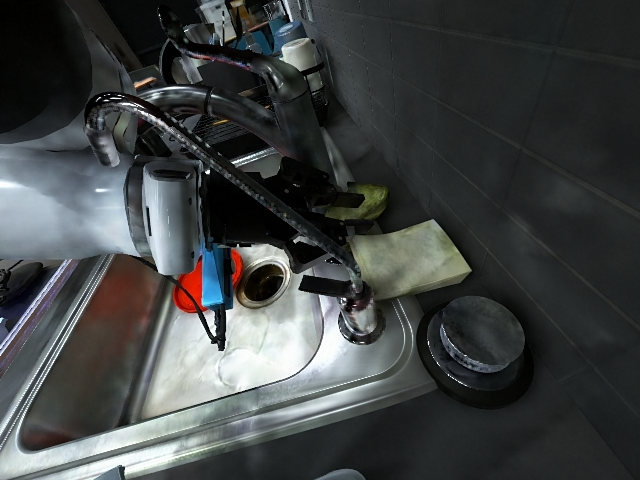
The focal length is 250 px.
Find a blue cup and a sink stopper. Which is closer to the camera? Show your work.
Blue cup: at (285, 34), depth ≈ 57.1 cm
Sink stopper: at (480, 344), depth ≈ 16.8 cm
Depths: 16.8 < 57.1
Answer: sink stopper
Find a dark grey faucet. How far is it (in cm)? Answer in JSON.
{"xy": [278, 83], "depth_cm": 25.0}
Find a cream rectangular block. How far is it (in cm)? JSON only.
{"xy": [414, 268], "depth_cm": 24.2}
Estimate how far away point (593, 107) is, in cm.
10.2
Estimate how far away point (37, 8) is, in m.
0.098
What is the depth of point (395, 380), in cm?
20.2
